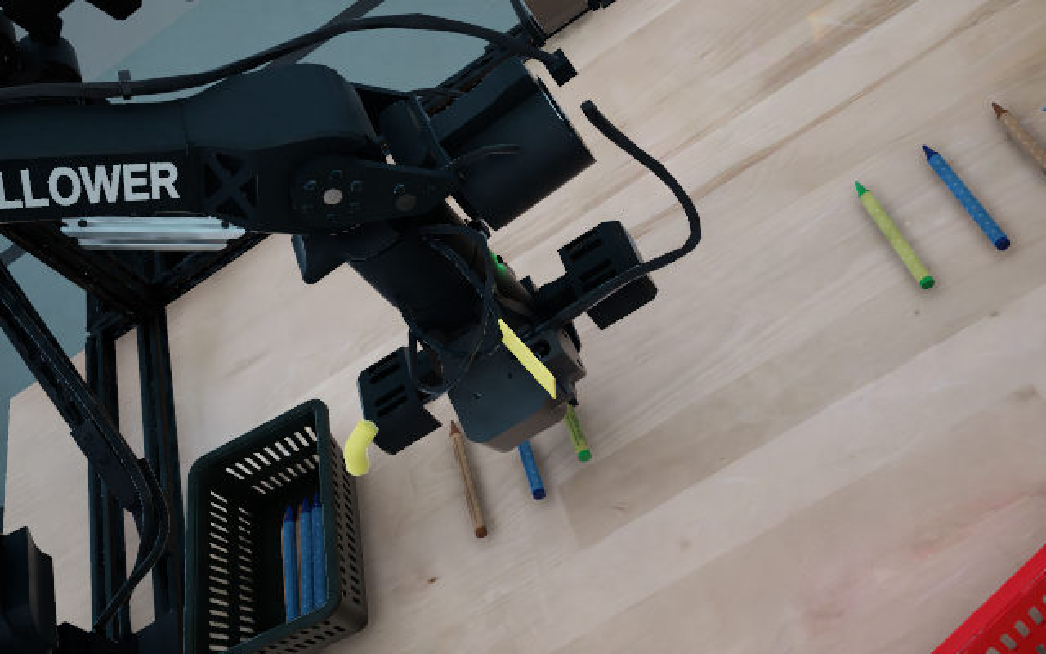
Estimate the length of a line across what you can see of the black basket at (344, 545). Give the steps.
Physical size ≈ 11.3 cm
Edges: (186, 526), (359, 526)
Size in the image = 359 - 186 = 173 px
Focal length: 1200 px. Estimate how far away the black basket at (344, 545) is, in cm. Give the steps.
Distance from the camera = focal length · physical size / size in the image = 1200 · 11.3 / 173 = 78.4 cm
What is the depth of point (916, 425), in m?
0.625
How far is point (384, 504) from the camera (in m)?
0.784
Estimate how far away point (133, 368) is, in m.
1.010
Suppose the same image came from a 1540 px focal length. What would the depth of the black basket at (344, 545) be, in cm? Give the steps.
Distance from the camera = focal length · physical size / size in the image = 1540 · 11.3 / 173 = 100.6 cm
